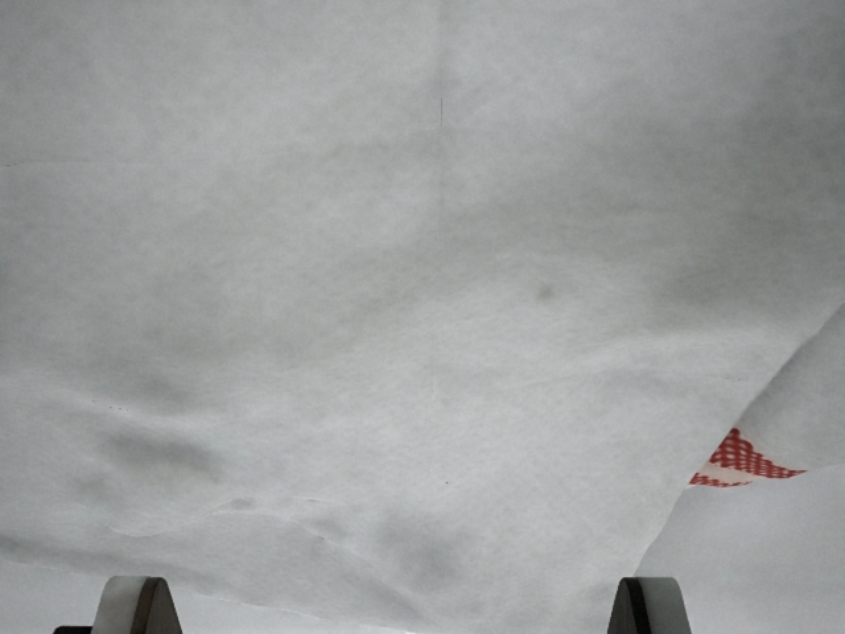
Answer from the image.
sideways offset of the surface at (x=196, y=1) from fingertips: Left by 2 centimetres.
fingertip approach distance the surface at (x=519, y=511): 3 centimetres.
measured depth of the surface at (x=329, y=95): 9 centimetres.
the surface at (x=519, y=511) lateral position vs fingertips: Right by 2 centimetres.
